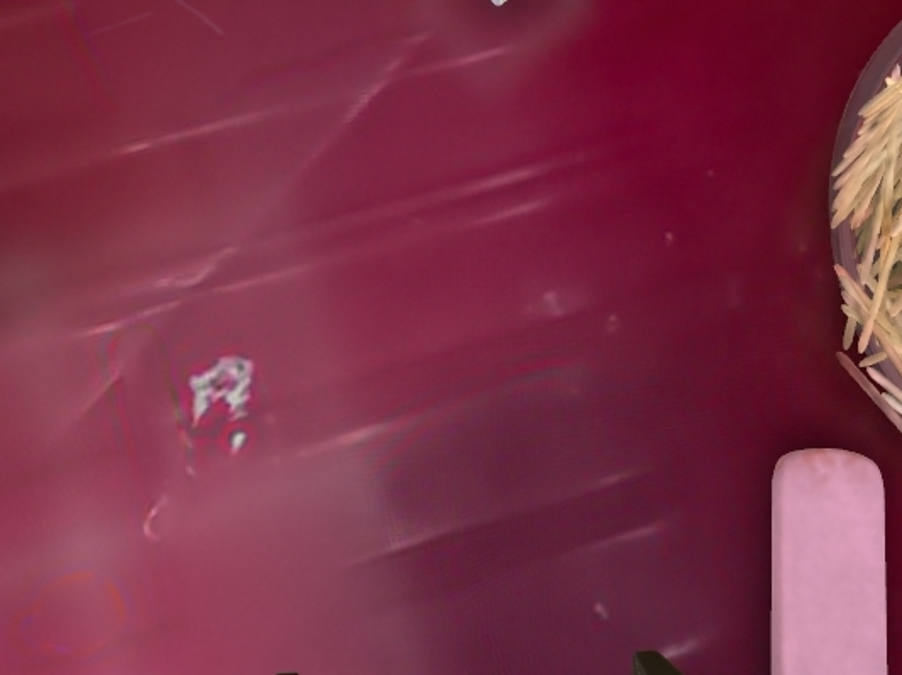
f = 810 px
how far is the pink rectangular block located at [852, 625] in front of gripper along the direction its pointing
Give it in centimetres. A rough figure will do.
approx. 6 centimetres
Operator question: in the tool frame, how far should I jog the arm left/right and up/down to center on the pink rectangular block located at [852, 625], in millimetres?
86 millimetres right; 43 millimetres down
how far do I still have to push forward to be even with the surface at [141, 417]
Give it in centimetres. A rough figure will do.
approx. 9 centimetres
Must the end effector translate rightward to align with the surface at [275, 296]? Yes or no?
no
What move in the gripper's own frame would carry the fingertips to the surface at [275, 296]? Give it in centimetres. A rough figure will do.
4 centimetres left; 2 centimetres up; 11 centimetres forward
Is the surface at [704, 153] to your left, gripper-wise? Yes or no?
no
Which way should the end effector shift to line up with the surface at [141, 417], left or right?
left
